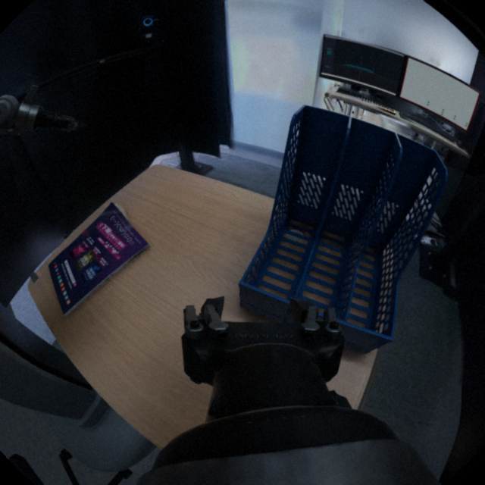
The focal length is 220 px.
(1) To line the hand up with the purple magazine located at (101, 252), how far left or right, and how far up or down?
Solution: 36 cm left, 2 cm up
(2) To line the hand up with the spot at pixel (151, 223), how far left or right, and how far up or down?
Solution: 25 cm left, 9 cm up
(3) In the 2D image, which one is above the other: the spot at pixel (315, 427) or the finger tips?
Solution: the finger tips
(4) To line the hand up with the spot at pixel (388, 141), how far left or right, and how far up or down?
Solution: 23 cm right, 23 cm up
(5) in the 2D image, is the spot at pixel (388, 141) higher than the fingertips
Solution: yes
